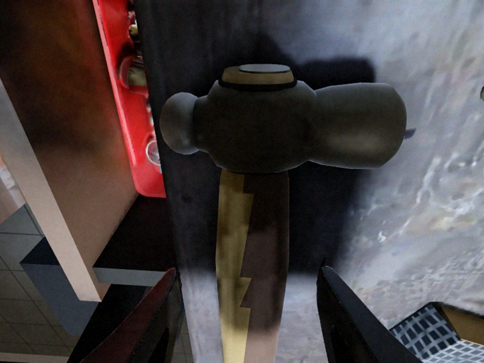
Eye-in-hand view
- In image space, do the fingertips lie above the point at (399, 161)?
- No.
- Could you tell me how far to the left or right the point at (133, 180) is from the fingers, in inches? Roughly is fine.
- For the point at (133, 180): 4 in to the left.
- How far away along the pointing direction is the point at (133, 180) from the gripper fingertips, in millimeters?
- Still 148 mm.
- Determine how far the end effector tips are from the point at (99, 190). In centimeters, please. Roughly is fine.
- That's about 15 cm.
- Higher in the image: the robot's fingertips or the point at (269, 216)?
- The point at (269, 216) is higher in the image.
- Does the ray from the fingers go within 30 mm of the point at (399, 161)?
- no
